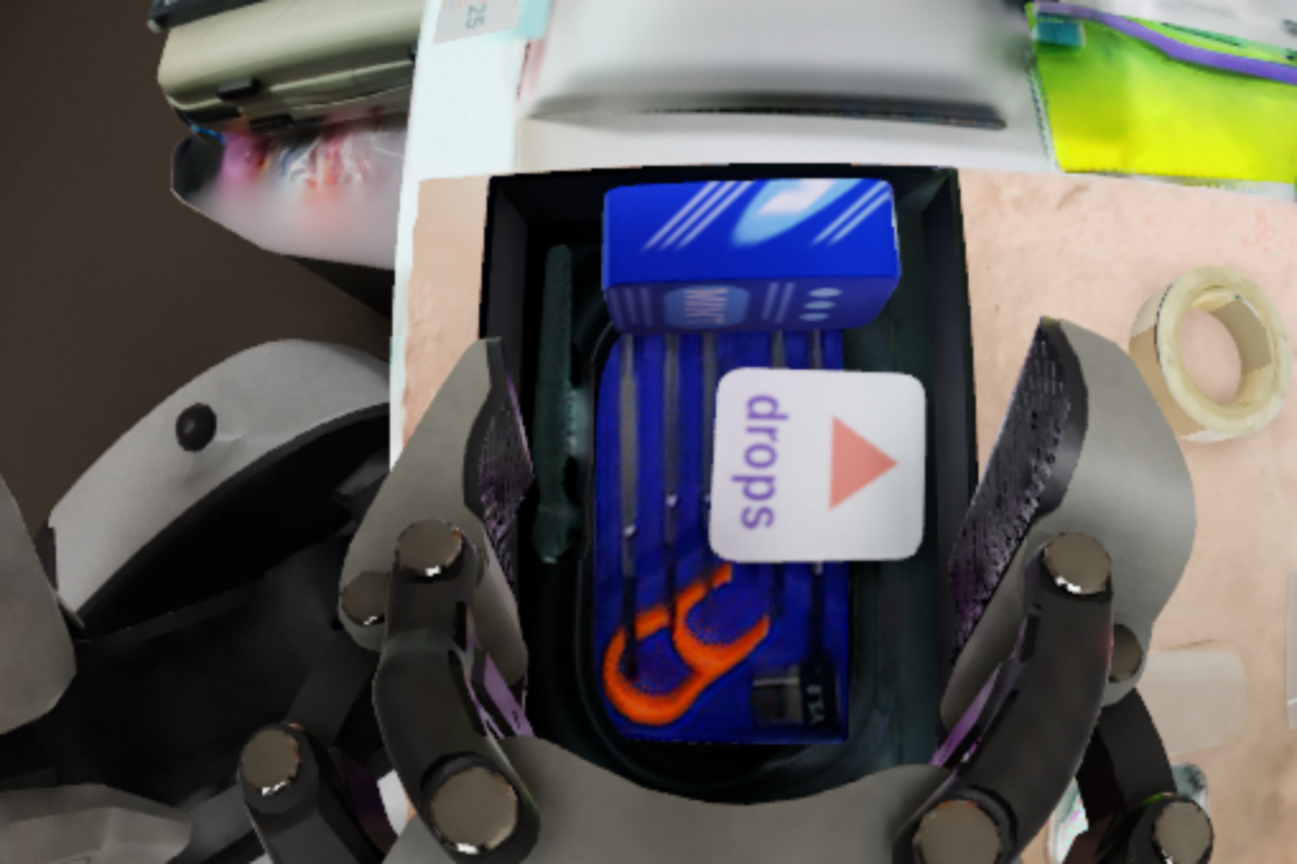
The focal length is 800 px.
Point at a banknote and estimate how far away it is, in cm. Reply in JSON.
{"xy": [490, 3], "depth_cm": 27.8}
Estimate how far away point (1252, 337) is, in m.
0.233
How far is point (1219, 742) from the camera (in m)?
0.226
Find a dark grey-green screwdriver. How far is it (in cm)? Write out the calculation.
Location: (569, 452)
Edge pixels: (560, 562), (567, 247)
Size in pixels = sqrt((567 - 560)^2 + (562 - 247)^2) = 315 px
Physical size: about 8.3 cm
Depth = focal length * physical size / size in pixels = 800 * 8.3 / 315 = 21.1 cm
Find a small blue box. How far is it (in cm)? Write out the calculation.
Location: (844, 266)
Edge pixels: (604, 260), (899, 251)
Size in pixels = sqrt((899 - 604)^2 + (260 - 251)^2) = 295 px
Physical size: about 6.6 cm
Depth = focal length * physical size / size in pixels = 800 * 6.6 / 295 = 17.9 cm
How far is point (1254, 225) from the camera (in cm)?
24.9
